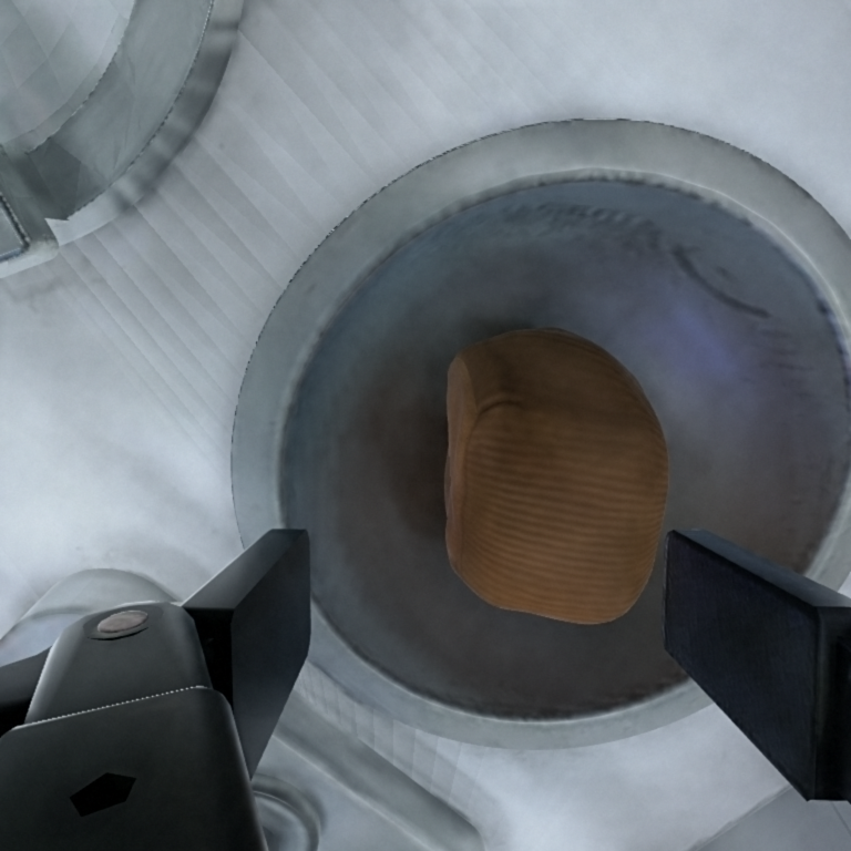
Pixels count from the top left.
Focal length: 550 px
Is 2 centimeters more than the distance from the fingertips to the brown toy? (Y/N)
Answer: N
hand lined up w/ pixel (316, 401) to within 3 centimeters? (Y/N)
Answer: N
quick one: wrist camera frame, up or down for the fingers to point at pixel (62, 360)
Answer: up
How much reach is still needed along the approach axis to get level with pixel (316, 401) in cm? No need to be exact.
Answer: 5
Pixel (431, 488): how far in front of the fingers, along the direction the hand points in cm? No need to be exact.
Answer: 9
